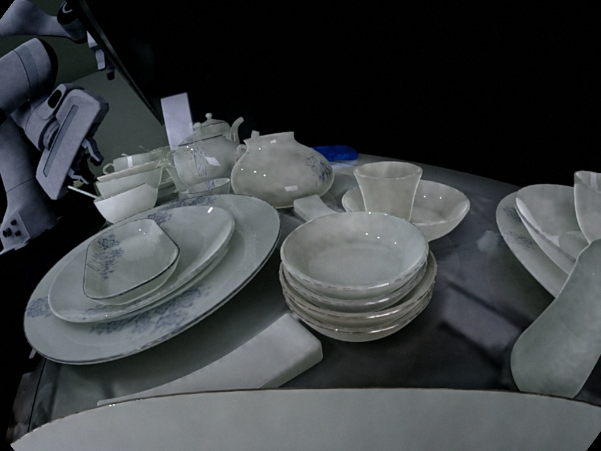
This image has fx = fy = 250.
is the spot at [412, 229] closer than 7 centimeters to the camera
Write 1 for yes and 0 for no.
0

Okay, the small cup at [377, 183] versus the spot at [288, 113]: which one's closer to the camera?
the small cup at [377, 183]

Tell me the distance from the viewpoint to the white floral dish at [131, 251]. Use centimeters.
roughly 20.6 centimeters

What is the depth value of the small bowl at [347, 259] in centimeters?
roughly 13.1 centimeters

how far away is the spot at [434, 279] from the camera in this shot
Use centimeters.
roughly 10.0 centimeters

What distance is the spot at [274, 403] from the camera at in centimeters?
roughly 6.1 centimeters

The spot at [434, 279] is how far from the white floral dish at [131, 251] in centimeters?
roughly 24.9 centimeters

